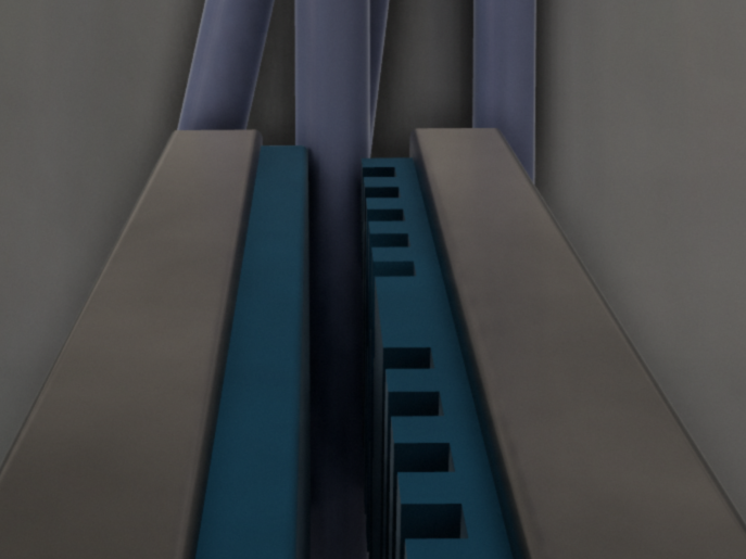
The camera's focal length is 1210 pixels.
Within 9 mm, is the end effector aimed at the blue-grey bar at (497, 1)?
no
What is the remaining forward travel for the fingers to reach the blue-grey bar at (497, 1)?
around 1.9 cm
